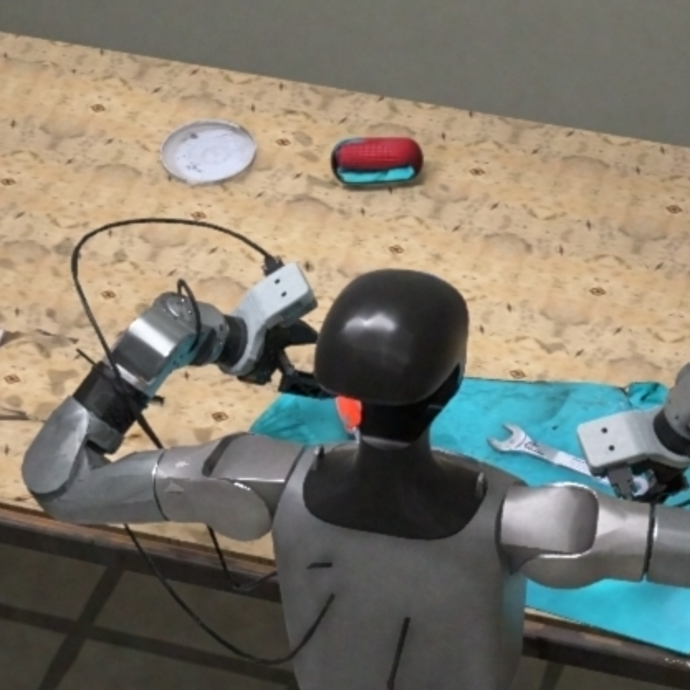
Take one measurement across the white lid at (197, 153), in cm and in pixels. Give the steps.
Physical span ≈ 10.9 cm
Edge pixels: (160, 153), (256, 153)
Span in pixels = 256 − 160 = 96 px
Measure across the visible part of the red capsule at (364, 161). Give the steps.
Physical span ≈ 10.3 cm
Edge pixels: (331, 161), (423, 161)
Span in pixels = 423 − 331 = 92 px
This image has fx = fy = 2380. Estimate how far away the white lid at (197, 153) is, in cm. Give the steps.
Distance from the camera = focal length × physical span / span in pixels = 2380 × 10.9 / 96 = 270.2 cm
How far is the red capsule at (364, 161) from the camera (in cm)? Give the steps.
Distance from the camera = focal length × physical span / span in pixels = 2380 × 10.3 / 92 = 266.5 cm
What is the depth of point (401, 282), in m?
1.90
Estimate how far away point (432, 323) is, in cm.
188.3
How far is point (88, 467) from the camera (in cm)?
212.4
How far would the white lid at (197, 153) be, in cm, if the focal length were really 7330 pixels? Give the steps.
Distance from the camera = focal length × physical span / span in pixels = 7330 × 10.9 / 96 = 832.3 cm
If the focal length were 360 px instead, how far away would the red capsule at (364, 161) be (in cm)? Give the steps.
Distance from the camera = focal length × physical span / span in pixels = 360 × 10.3 / 92 = 40.3 cm
